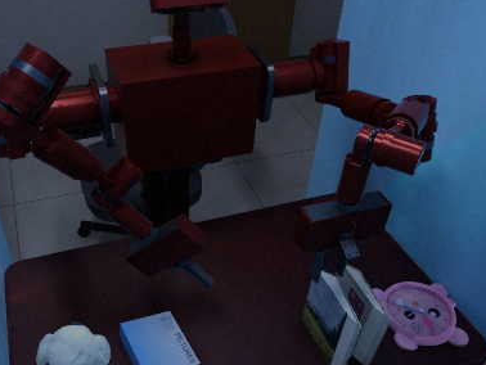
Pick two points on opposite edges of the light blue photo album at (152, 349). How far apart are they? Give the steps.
Physical size ≈ 12.6 cm
Edge pixels: (131, 359), (183, 335)
Size in pixels = √((183 − 131)² + (359 − 335)²) = 57 px
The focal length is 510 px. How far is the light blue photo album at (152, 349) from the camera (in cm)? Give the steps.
Depth = focal length × physical size ÷ size in pixels = 510 × 12.6 ÷ 57 = 112.7 cm
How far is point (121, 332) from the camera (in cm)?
113.9
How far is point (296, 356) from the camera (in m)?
1.137
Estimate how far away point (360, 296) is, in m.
1.061
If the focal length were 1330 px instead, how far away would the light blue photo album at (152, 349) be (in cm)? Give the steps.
Depth = focal length × physical size ÷ size in pixels = 1330 × 12.6 ÷ 57 = 294.0 cm
